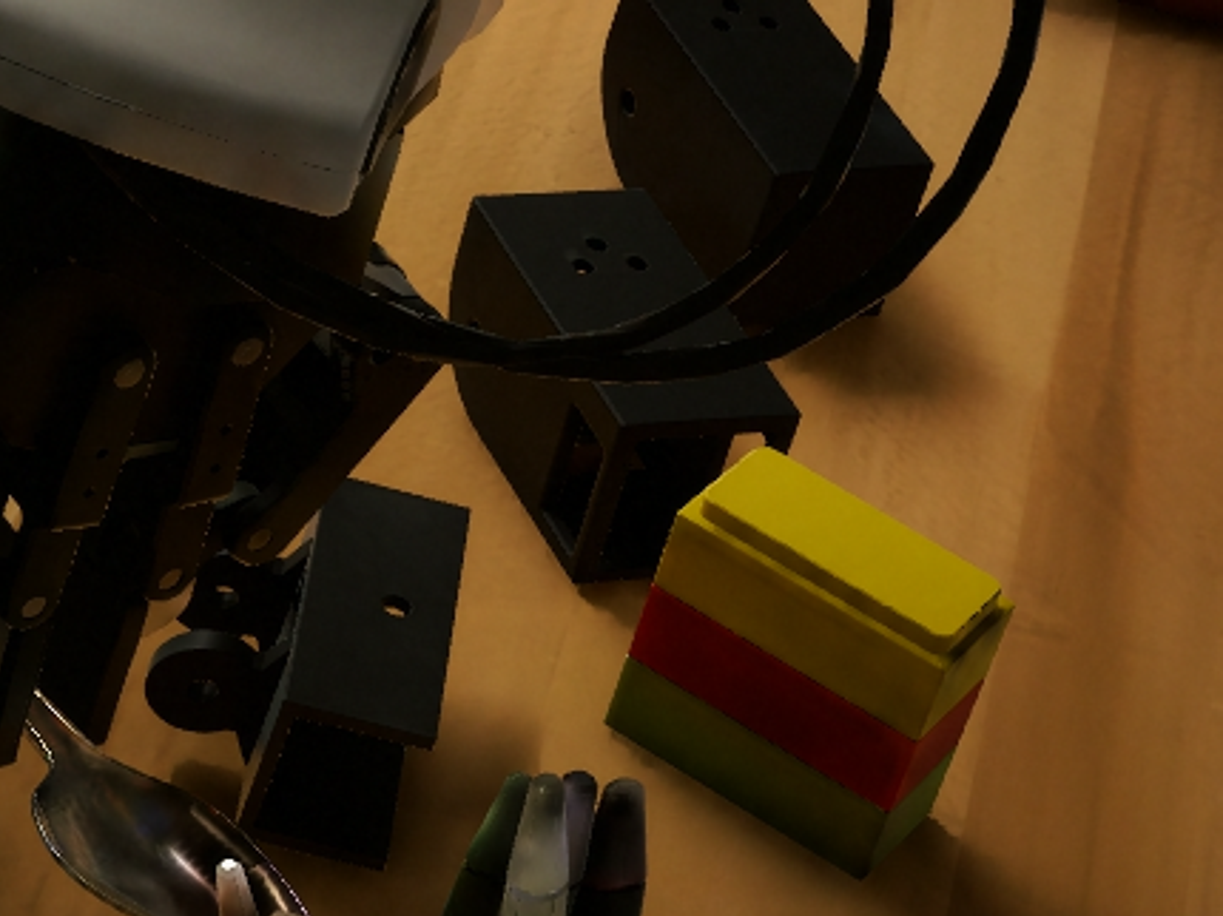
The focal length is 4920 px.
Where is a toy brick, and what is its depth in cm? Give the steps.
Position in the image: (752, 564)
Opposite edges: (691, 501), (984, 677)
Size in the image = √((984 - 691)² + (677 - 501)²) = 342 px
Real size ≈ 6.9 cm
Distance = focal length × real size / size in the image = 4920 × 6.9 / 342 = 99.3 cm
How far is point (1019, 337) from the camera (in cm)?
117.6
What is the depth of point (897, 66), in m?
1.261
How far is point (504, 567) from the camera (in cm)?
105.9
